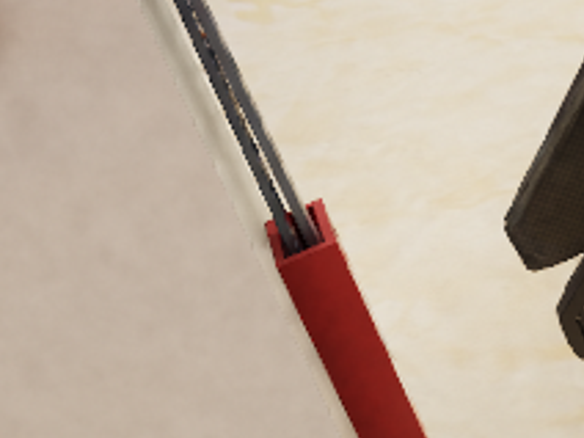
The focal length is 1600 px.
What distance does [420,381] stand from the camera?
16.80 inches

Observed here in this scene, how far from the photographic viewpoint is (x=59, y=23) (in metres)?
0.260

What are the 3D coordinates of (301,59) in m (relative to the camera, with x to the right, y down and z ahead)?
(0.004, -0.064, 0.647)

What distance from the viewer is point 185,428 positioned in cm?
28.4

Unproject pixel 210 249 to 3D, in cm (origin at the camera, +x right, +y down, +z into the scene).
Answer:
(-1.4, 0.5, 27.4)

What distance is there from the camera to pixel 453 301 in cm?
45.8

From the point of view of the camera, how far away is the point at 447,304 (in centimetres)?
45.7

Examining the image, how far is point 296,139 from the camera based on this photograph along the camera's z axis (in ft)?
1.908

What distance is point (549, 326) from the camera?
0.434m

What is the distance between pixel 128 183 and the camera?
10.61 inches

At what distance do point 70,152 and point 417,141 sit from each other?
29.9cm

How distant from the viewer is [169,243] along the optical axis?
273 mm

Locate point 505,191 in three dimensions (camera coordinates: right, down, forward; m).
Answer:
(0.067, -0.009, 0.508)
